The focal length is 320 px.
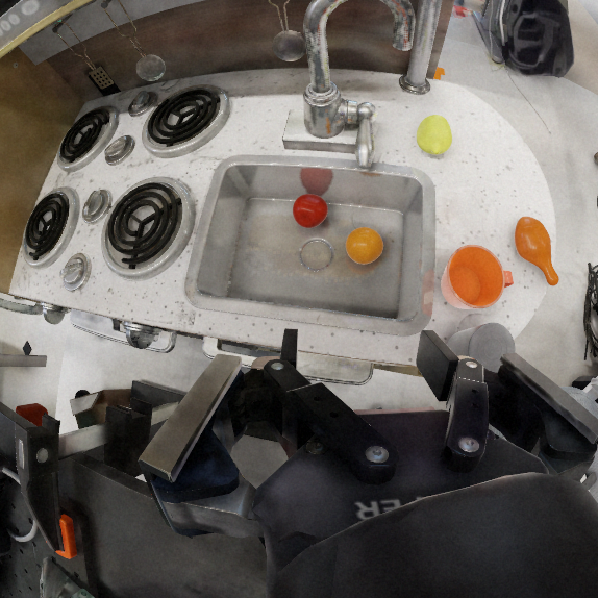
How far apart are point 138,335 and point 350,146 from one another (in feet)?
1.123

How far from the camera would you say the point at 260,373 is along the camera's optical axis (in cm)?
12.2

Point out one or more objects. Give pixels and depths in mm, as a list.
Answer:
- orange-red cup (459, 285): 285 mm
- hanging skimmer (144, 69): 323 mm
- orange fruit (357, 244): 340 mm
- yellow lemon (437, 143): 292 mm
- faucet (324, 5): 172 mm

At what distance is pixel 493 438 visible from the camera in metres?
0.077

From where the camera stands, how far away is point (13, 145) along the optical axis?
1.055 ft

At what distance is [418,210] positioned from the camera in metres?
0.322

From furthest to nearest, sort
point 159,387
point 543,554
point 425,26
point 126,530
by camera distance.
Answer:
point 159,387
point 425,26
point 126,530
point 543,554

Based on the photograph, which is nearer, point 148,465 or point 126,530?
point 148,465

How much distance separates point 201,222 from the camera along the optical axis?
1.111ft

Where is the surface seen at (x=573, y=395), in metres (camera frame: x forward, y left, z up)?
(0.336, -0.409, -0.142)

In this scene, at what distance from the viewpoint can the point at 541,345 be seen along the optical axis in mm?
760

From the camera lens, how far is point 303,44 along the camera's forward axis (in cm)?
28.6

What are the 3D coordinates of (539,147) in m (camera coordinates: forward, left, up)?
(0.888, -0.922, 0.589)

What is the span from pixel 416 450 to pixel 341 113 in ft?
1.032

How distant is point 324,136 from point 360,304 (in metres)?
0.195

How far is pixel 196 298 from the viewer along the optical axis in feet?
1.050

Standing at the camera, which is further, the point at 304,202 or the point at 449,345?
the point at 304,202

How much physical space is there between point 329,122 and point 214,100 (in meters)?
0.178
